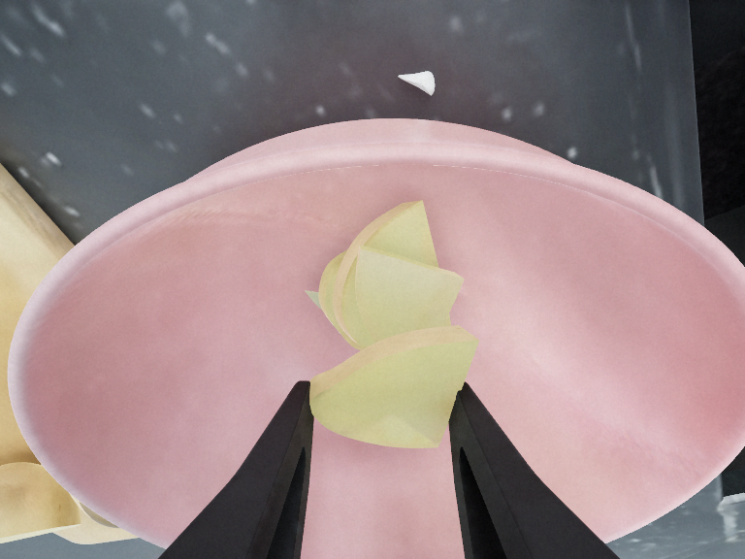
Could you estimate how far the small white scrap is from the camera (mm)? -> 109 millimetres, roughly.
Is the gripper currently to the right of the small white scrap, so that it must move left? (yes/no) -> no
